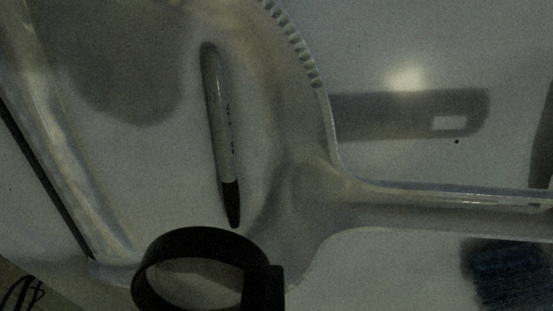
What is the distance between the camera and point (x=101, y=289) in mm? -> approximately 298 mm
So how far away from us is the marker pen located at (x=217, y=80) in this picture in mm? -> approximately 163 mm
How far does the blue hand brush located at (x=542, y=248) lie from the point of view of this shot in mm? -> approximately 237 mm
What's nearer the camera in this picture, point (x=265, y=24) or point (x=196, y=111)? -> point (x=265, y=24)
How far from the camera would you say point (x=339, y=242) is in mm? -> approximately 260 mm
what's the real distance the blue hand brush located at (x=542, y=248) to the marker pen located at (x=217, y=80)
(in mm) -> approximately 277 mm
